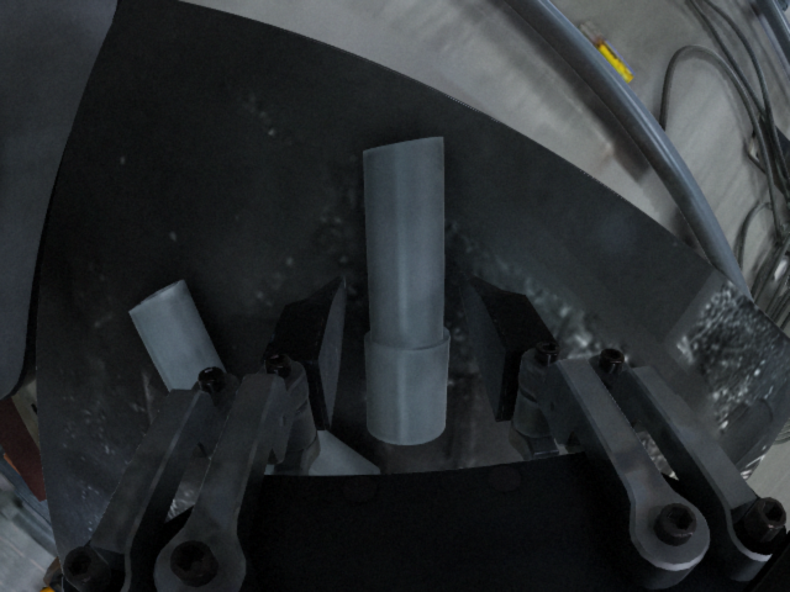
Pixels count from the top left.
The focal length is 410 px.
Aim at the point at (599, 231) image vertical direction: up
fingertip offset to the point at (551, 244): right by 58 mm / up by 9 mm / forward by 13 mm
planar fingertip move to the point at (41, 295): left by 177 mm / down by 8 mm
